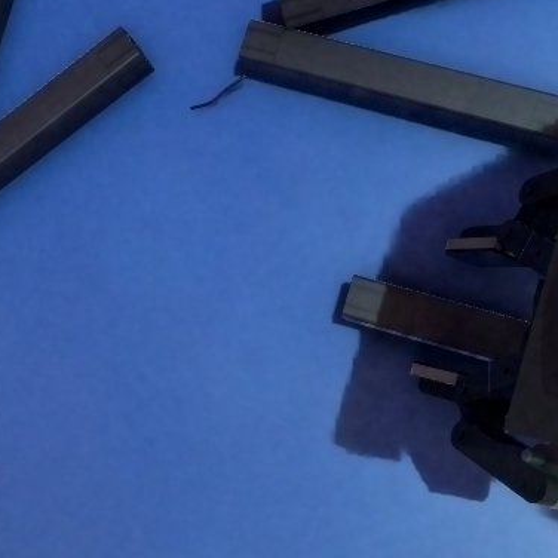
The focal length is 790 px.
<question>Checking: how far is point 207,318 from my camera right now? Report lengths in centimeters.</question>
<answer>about 41.3 centimetres</answer>
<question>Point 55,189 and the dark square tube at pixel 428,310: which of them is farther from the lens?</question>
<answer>point 55,189</answer>
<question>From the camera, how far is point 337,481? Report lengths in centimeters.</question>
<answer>about 38.3 centimetres</answer>
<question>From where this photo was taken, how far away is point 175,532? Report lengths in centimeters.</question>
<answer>about 39.7 centimetres</answer>
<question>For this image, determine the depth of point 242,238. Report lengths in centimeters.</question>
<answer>about 41.6 centimetres</answer>
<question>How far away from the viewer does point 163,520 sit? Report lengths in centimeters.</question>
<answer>about 40.0 centimetres</answer>
